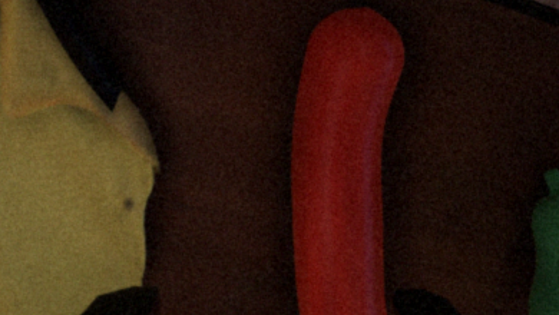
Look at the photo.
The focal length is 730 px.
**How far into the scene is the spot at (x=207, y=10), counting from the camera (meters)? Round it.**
about 0.20 meters

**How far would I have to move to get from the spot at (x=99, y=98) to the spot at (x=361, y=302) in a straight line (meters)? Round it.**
about 0.09 meters

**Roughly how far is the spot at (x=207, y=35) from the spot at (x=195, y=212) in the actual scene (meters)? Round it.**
about 0.05 meters

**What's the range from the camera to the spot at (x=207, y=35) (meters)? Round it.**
about 0.20 meters

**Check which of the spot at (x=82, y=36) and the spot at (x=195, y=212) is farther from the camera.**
the spot at (x=195, y=212)

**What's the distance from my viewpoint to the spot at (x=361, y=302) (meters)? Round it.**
about 0.20 meters

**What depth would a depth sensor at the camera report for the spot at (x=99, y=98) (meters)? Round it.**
about 0.19 meters

